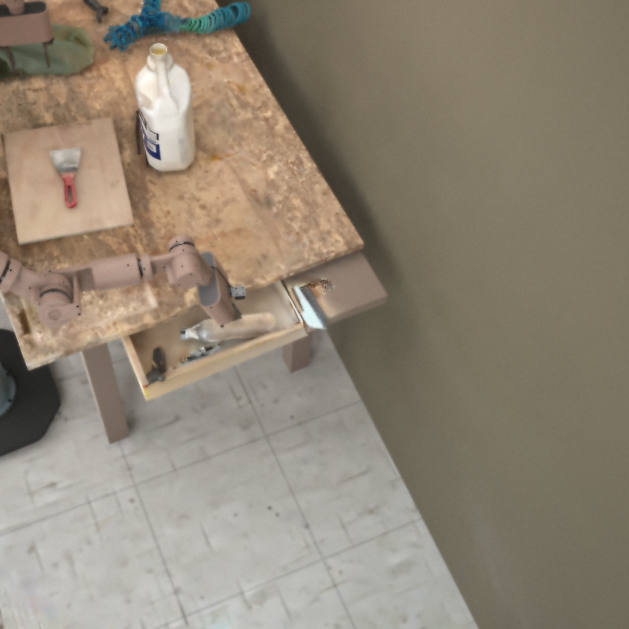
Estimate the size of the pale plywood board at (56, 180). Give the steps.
True size ≈ 29.2 cm
Endpoints: (9, 189), (122, 169)
Apparent size = √((122 − 9)² + (189 − 169)²) = 115 px
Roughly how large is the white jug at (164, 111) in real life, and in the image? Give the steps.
True size ≈ 32.1 cm
Endpoints: (160, 43), (168, 171)
Apparent size = √((168 − 160)² + (171 − 43)²) = 128 px
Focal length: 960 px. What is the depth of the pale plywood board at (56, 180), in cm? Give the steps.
Distance = focal length × true size ÷ apparent size = 960 × 29.2 ÷ 115 = 243.8 cm
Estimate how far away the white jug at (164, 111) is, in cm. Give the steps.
Distance = focal length × true size ÷ apparent size = 960 × 32.1 ÷ 128 = 240.8 cm
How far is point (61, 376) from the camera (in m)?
3.214
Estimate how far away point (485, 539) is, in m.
2.557
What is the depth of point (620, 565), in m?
1.899
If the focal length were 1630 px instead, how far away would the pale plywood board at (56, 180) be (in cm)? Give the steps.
Distance = focal length × true size ÷ apparent size = 1630 × 29.2 ÷ 115 = 413.9 cm
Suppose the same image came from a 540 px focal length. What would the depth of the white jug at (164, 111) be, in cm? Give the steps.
Distance = focal length × true size ÷ apparent size = 540 × 32.1 ÷ 128 = 135.4 cm
